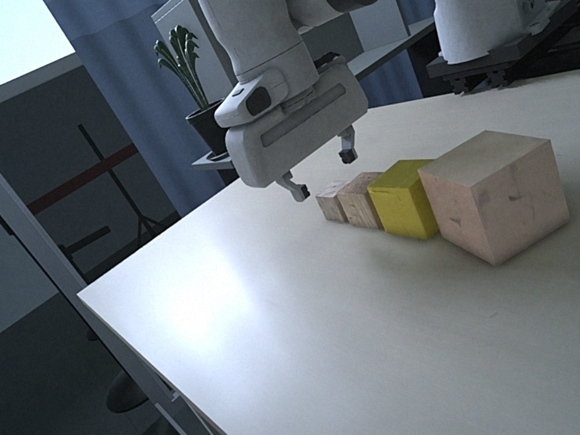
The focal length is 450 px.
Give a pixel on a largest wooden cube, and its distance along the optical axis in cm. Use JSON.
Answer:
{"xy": [516, 179], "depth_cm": 36.9}

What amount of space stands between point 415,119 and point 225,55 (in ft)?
2.96

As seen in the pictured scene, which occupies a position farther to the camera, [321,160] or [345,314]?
[321,160]

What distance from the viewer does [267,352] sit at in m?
0.43

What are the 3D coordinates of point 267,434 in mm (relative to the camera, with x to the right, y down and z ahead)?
(-17, 164, 344)

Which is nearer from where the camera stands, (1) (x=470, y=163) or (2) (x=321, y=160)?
(1) (x=470, y=163)

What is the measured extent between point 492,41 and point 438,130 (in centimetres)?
16.6

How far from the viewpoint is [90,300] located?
30.30 inches

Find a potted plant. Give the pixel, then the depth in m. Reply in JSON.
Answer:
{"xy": [201, 116], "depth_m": 1.257}

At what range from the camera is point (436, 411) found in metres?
0.30

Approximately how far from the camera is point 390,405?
0.32m

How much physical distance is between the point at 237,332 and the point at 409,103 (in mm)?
637

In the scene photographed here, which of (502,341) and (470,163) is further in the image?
(470,163)

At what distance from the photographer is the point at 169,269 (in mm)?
727

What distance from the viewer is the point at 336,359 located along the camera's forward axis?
1.245 ft

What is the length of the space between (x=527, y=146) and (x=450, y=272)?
0.12m

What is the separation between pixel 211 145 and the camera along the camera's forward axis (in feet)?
4.32

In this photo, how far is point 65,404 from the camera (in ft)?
6.63

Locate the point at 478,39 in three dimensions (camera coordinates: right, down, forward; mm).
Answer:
(303, -285, 727)
